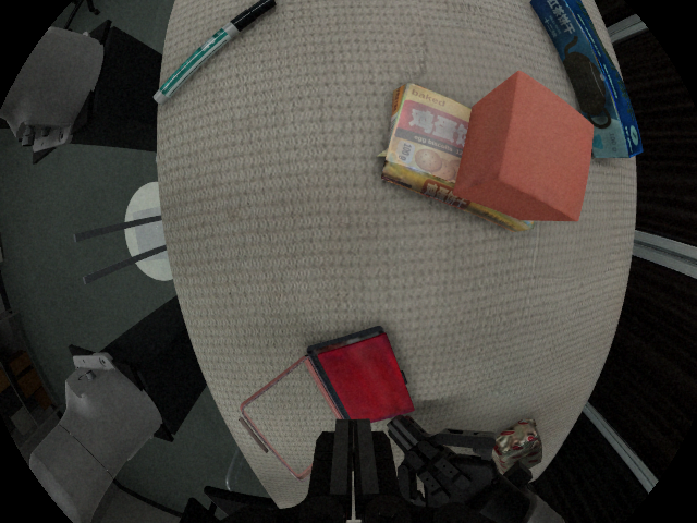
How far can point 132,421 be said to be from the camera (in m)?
0.233

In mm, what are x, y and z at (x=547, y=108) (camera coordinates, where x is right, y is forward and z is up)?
(119, 106, 92)

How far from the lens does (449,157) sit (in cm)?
18.4

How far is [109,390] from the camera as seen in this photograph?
22.8 centimetres

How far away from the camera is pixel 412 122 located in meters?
0.179

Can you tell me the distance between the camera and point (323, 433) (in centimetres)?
8.5

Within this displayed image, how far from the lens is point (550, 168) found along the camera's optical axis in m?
0.115

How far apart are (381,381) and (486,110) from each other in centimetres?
25.5

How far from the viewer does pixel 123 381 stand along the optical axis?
0.256 metres

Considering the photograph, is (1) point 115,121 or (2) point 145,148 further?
(2) point 145,148

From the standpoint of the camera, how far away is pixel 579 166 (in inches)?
4.44

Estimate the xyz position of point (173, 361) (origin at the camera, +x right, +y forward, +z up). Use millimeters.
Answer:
(-299, 356, -171)

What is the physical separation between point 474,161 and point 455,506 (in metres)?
0.183

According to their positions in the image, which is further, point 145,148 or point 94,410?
point 145,148

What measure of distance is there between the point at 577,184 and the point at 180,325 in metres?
0.580

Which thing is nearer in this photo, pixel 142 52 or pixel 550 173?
pixel 550 173

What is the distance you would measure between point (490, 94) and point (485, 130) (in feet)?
0.101
